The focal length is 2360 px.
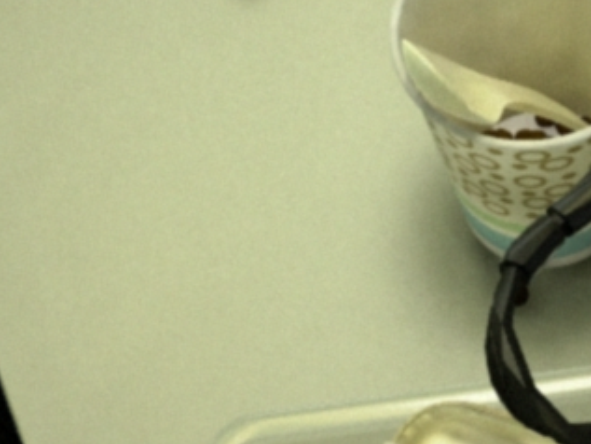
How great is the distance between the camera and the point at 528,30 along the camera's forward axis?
31.84 inches

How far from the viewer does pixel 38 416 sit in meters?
0.829

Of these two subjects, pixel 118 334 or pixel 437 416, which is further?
pixel 118 334

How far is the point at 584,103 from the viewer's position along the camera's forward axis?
0.837 meters

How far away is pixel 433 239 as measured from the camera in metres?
0.838

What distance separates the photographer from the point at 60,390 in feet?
2.730

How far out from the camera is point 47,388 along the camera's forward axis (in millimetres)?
833

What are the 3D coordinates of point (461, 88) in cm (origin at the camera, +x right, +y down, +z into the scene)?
(5.2, -4.2, 74.4)

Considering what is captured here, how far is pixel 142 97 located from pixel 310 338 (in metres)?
0.120

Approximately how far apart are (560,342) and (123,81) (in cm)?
19.6

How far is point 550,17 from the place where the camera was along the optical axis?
802 mm

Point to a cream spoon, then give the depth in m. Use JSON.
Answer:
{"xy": [461, 84], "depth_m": 0.745}

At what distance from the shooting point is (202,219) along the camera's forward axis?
0.855m

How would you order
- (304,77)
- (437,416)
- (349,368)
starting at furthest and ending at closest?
(304,77) → (349,368) → (437,416)

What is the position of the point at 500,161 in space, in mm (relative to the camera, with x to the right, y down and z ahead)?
(64, -19, 739)

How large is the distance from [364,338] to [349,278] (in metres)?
0.024

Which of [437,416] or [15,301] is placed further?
[15,301]

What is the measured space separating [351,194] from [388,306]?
0.047 metres
